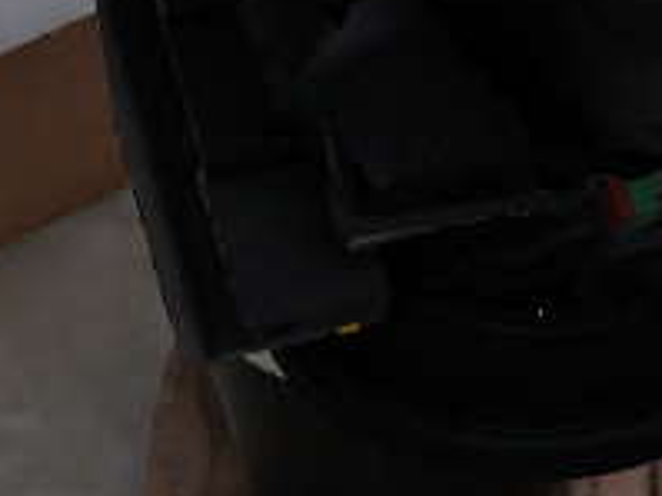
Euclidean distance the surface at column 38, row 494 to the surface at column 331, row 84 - 0.282 m
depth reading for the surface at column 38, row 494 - 0.576 m
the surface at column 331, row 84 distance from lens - 0.312 m
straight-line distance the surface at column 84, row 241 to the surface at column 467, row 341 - 0.266 m
